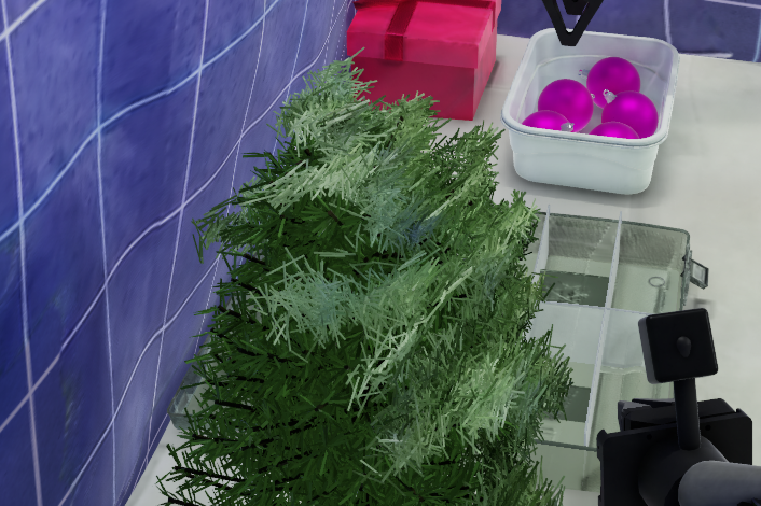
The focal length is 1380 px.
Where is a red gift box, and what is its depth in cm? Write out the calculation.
Position in the image: (444, 31)
Endpoints: (355, 13), (494, 26)
Apparent size = √((494 - 355)² + (26 - 13)²) = 140 px
Real size ≈ 15.1 cm
Depth = focal length · real size / apparent size = 1380 · 15.1 / 140 = 148.8 cm
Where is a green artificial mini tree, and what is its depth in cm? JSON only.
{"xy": [382, 375], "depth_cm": 63.8}
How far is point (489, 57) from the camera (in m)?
1.54
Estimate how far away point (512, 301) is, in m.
0.73
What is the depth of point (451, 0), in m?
1.50
